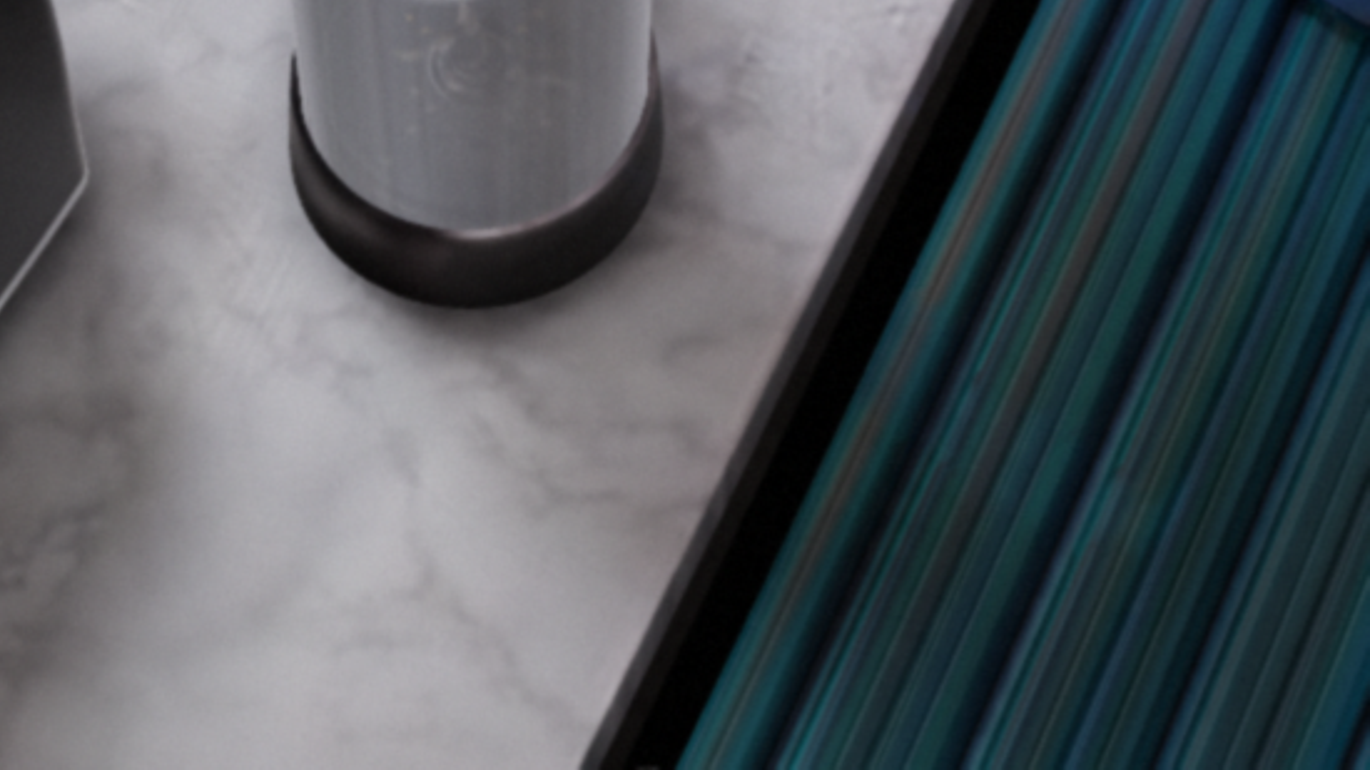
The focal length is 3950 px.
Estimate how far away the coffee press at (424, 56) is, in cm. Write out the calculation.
Physical size: about 9.4 cm
Opposite edges: (291, 65), (654, 43)
Size in pixels = sqrt((654 - 291)^2 + (65 - 43)^2) = 364 px
Distance from the camera = focal length * physical size / size in pixels = 3950 * 9.4 / 364 = 102.0 cm
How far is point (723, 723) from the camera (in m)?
1.019
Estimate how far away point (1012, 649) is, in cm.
103.6
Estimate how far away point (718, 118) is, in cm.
109.9
